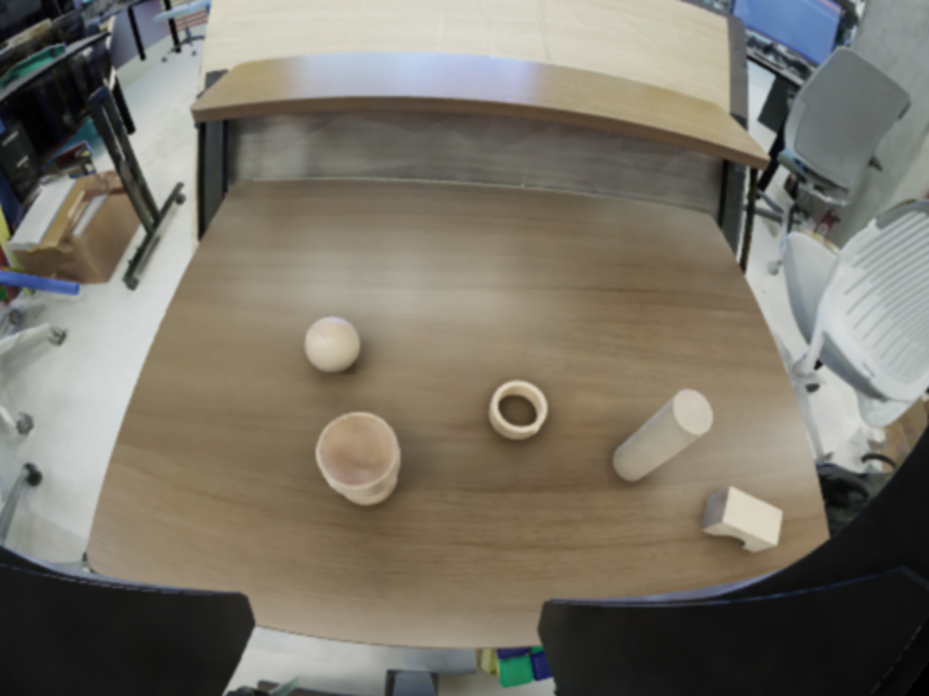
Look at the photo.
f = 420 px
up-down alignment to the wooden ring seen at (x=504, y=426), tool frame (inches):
1.0 down
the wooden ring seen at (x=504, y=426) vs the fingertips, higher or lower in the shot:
higher
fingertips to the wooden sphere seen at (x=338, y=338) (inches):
8.8
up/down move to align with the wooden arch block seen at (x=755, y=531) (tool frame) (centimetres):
9.3 down
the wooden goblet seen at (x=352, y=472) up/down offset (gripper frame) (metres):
0.038 down
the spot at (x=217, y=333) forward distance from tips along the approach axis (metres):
0.264
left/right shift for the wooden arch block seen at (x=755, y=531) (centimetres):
25.0 to the right
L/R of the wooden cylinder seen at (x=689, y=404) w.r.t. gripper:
right
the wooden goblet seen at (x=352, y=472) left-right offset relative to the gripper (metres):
0.033 to the left
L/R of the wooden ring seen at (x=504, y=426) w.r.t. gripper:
right
